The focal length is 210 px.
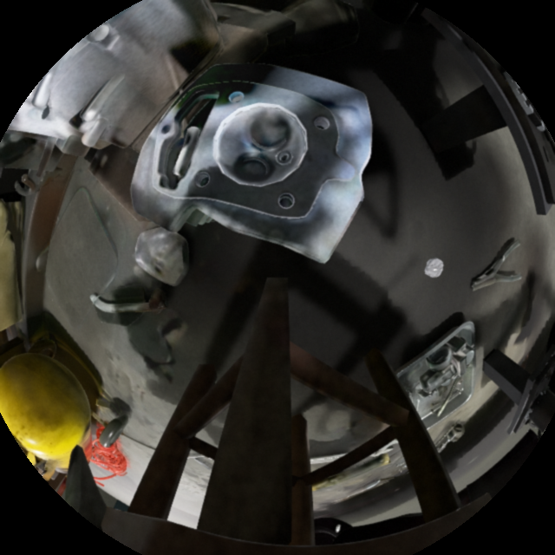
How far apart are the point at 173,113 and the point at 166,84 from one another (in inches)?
1.68

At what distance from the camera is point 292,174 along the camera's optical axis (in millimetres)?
114

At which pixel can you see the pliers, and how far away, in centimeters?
(478, 284), 23.1 centimeters

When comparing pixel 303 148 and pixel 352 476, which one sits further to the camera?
pixel 352 476

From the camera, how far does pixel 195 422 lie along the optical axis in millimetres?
145

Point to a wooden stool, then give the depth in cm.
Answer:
(267,481), 4.1 cm

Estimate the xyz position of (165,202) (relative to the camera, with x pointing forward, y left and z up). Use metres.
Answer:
(0.120, 0.073, 0.049)

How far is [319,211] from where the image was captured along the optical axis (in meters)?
0.12

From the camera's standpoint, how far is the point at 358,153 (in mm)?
112

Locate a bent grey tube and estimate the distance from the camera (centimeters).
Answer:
(122,308), 26.1 centimeters

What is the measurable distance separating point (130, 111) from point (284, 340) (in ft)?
0.67

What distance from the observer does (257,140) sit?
0.406ft

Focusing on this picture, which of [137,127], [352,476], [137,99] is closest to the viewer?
[137,99]

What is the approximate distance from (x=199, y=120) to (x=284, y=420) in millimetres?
203

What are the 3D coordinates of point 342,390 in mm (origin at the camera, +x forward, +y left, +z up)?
(130, -45, -79)

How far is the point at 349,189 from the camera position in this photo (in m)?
0.12

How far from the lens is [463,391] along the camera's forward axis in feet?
0.94

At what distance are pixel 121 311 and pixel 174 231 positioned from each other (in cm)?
23.8

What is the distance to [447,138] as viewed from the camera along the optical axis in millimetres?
161

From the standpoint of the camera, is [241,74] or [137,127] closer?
[241,74]
